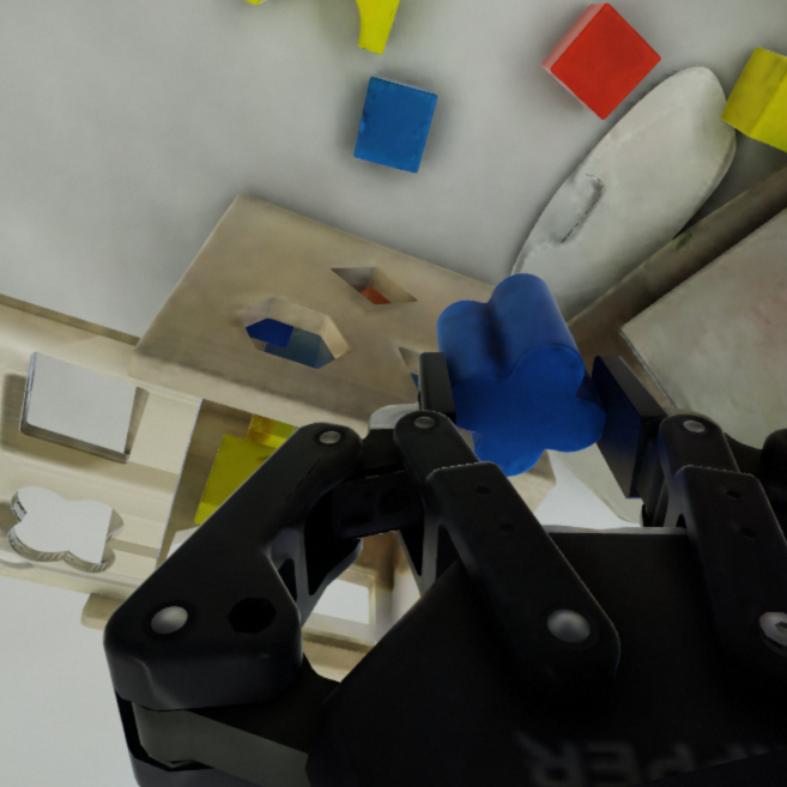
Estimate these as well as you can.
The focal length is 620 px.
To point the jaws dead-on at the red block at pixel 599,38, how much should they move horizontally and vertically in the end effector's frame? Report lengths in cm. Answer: Move 4.3 centimeters right and 9.3 centimeters up.
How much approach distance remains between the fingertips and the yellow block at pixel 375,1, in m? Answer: Something like 0.102 meters.
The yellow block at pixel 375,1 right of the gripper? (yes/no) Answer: no
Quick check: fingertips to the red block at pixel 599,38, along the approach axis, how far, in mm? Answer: Something like 104 millimeters.
